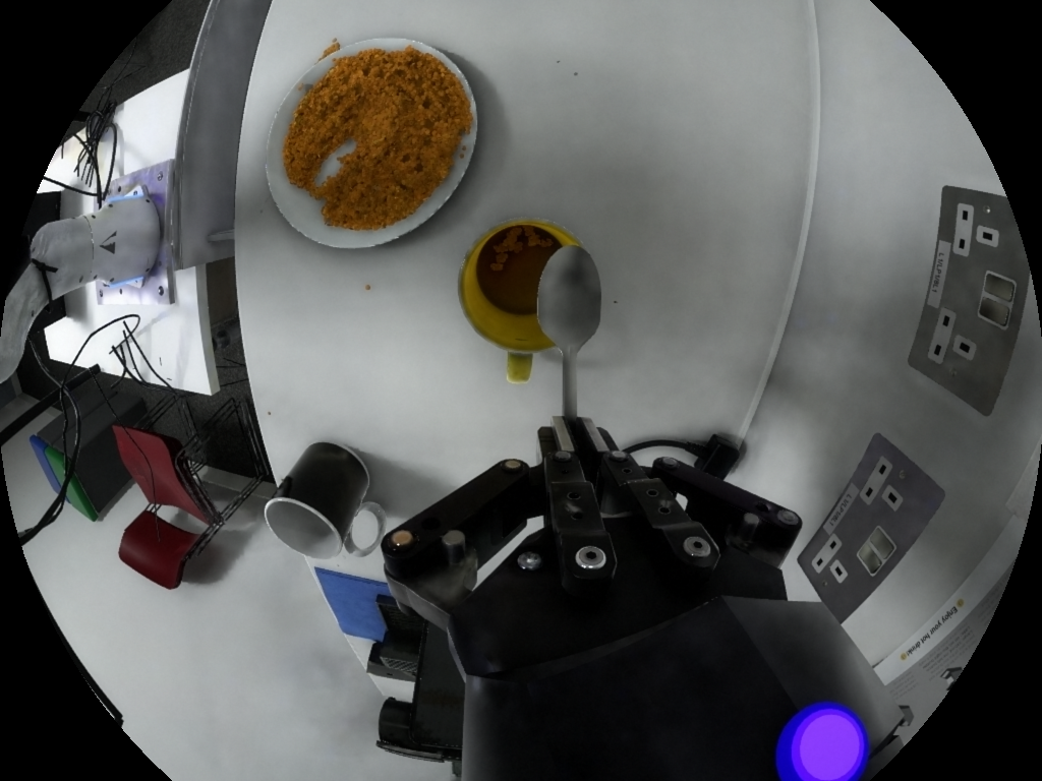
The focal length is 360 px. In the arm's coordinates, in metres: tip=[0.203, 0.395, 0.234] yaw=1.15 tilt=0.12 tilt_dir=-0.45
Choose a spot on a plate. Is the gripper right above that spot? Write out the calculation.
Plate: pixel (309, 180)
Going straight down, the gripper lands at: (541, 334)
Gap right in the image: about -0.206 m
Gap up in the image: about 0.147 m
Image right, in the arm's axes = (cos(yaw), sin(yaw)) = (cos(1.15), sin(1.15)) = (0.408, 0.913)
Image up, in the arm's axes = (-sin(yaw), cos(yaw)) = (-0.913, 0.408)
Move = gap right * image right + gap up * image up = -0.206 * (0.408, 0.913) + 0.147 * (-0.913, 0.408) = (-0.218, -0.128) m
Goal = tip + move = (0.203, 0.395) + (-0.218, -0.128) = (-0.015, 0.267) m
Length of the move = sqrt((-0.218)^2 + (-0.128)^2) = 0.253 m
Lined up (within 0.02 m)? 0.253 >= 0.02, so no
